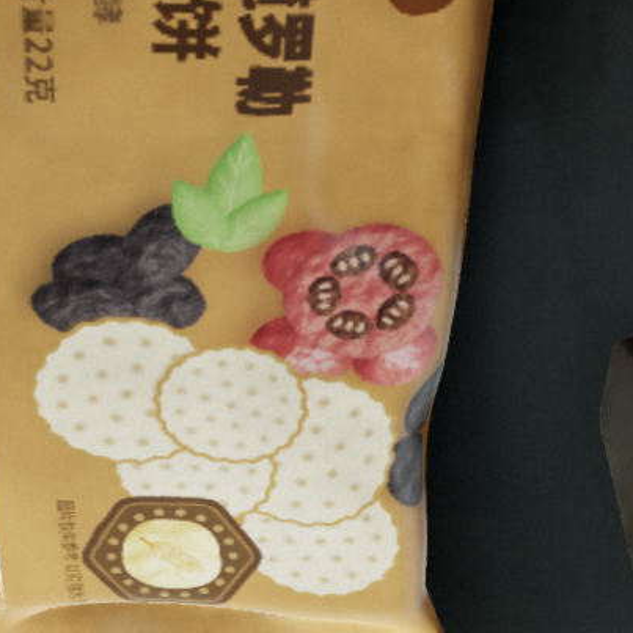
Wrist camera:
Left or right of the claw is the spot at (500, 552)?
Options: left | right

right

Teleop question: on the wrist feed, do I drive up or down to aim at the spot at (500, 552)?
Options: down | up

down

how far do I still have to push forward to be even with the spot at (244, 380)
No need to be exact.

1 centimetre

